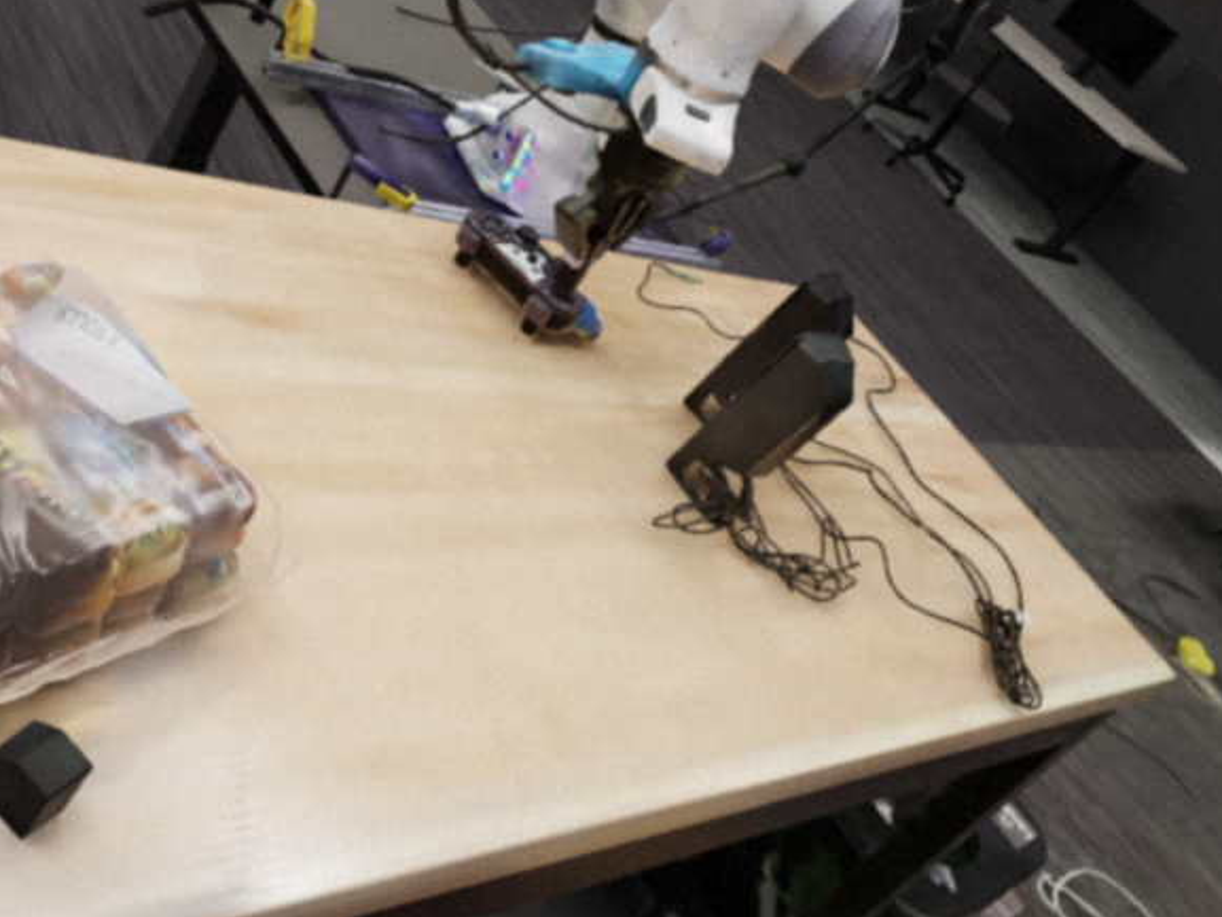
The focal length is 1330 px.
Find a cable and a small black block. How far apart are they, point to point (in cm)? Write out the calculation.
Cable: pixel (759, 555), depth ≈ 106.7 cm
Small black block: pixel (32, 793), depth ≈ 54.8 cm
Offset in the image plane ≈ 37.2 cm
Depth offset = 106.7 − 54.8 = 51.9 cm
Straight-line distance = √(offset in the image plane² + depth offset²) = √(37.2² + 51.9²) = 63.9 cm
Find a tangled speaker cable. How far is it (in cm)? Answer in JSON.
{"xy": [1013, 676], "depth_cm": 114.6}
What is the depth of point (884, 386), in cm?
152.6
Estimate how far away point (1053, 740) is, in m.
1.332
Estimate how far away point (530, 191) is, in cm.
155.7
